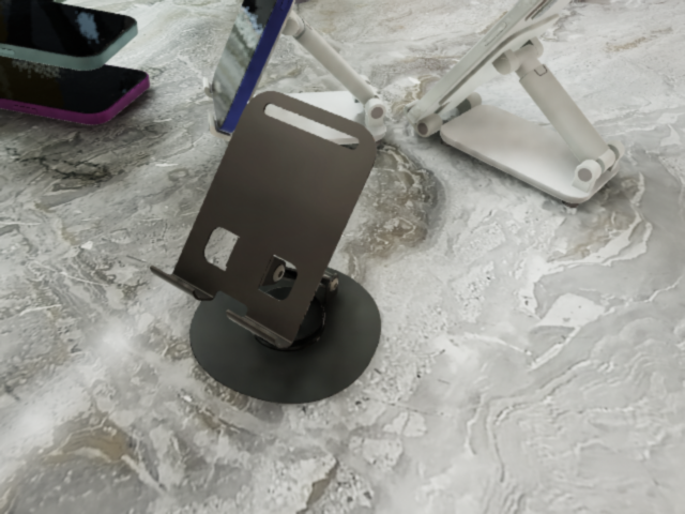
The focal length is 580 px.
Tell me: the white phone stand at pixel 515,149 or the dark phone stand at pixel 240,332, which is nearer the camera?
The dark phone stand is in front.
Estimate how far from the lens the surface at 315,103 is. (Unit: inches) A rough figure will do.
Close to 16 inches.
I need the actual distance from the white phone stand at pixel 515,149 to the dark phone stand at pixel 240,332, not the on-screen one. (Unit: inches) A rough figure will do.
Looks like 9 inches.
